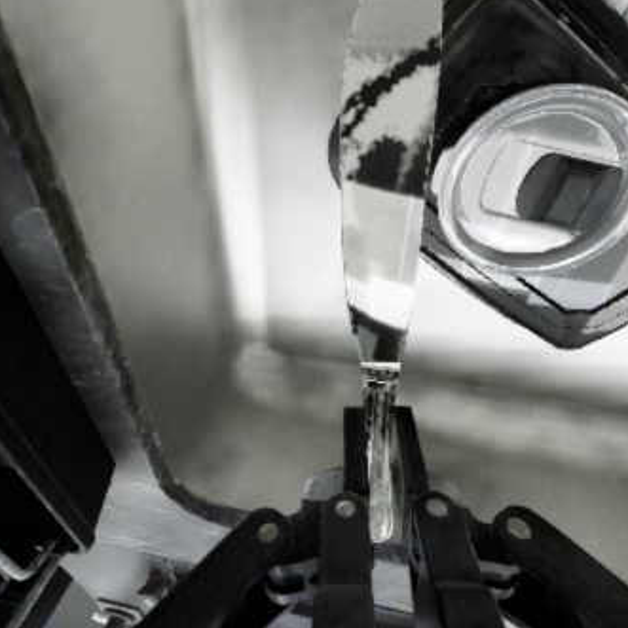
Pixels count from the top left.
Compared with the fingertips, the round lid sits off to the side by 3.2in to the right.
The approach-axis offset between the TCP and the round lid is 3.0in.
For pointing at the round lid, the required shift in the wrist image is up.
